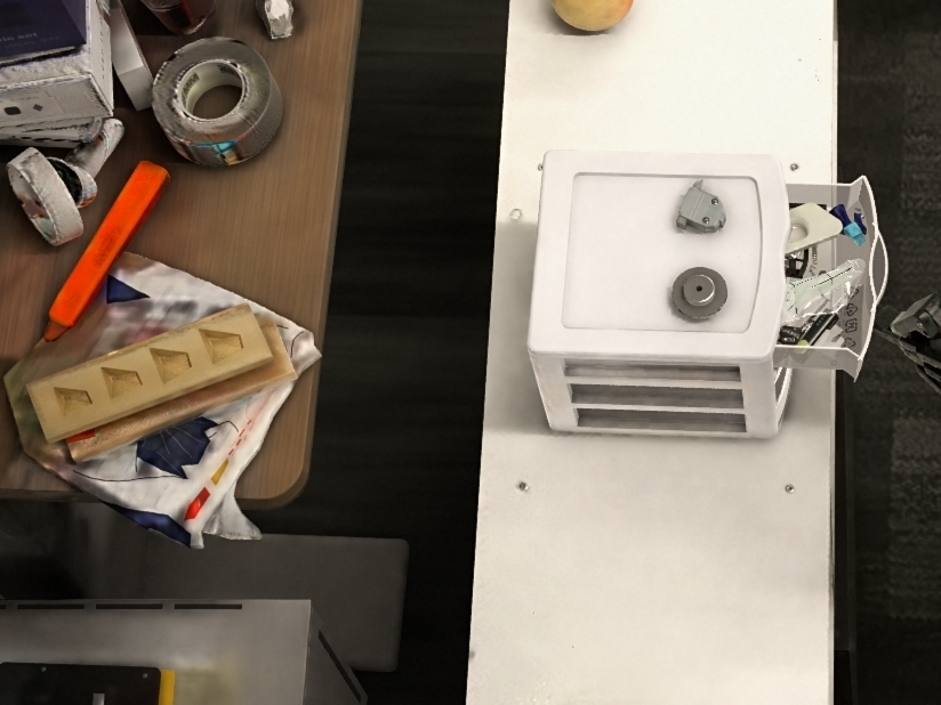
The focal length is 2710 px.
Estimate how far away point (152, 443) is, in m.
2.402
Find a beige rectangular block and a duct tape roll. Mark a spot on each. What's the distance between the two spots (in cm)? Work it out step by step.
Beige rectangular block: pixel (134, 410), depth ≈ 238.7 cm
Duct tape roll: pixel (177, 97), depth ≈ 250.4 cm
Gap across the image ≈ 28.4 cm
Depth gap = 250.4 - 238.7 = 11.7 cm
Total distance = √(gap across the image² + depth gap²) = √(28.4² + 11.7²) = 30.7 cm
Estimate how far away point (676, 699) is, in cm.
219.7
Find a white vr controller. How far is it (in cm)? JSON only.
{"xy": [43, 192], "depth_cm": 243.2}
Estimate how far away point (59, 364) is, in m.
2.440
